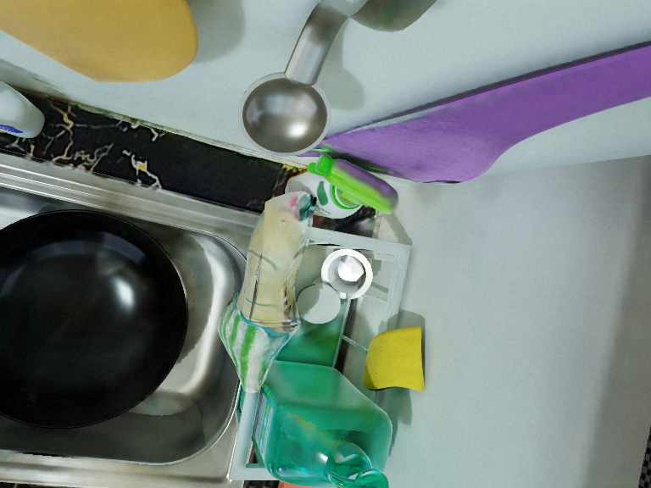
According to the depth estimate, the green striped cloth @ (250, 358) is 56.8cm from the camera.
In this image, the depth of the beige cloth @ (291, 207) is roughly 58.7cm.
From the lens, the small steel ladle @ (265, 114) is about 29.8cm away.
